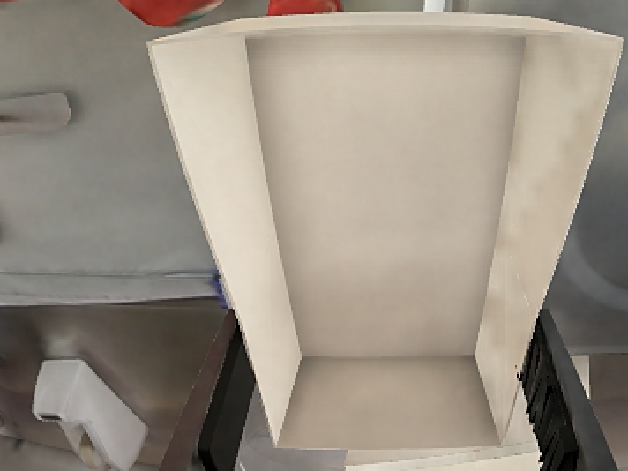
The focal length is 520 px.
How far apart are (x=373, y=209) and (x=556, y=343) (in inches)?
2.46

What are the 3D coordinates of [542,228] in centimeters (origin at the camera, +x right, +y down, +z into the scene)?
(5.3, -0.2, 11.3)

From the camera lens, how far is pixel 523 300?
5.02 inches

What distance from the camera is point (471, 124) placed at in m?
0.13

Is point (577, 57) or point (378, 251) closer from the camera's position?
point (577, 57)

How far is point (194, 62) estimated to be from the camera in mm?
99

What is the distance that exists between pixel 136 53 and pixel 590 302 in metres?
0.27

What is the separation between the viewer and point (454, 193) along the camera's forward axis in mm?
140

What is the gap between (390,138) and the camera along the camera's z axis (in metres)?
0.13

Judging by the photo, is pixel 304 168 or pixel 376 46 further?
pixel 304 168

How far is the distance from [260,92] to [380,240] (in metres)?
0.06

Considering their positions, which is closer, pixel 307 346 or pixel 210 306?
pixel 307 346

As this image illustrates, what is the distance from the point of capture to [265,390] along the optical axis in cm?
15.8

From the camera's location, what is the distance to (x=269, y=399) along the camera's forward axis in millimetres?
163

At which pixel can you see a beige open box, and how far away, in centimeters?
(447,201), 14.2 centimeters

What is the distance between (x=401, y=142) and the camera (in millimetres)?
132

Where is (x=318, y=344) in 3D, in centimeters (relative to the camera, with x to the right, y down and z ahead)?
(0.1, 4.0, 19.1)

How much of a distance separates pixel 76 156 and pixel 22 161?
5.0cm
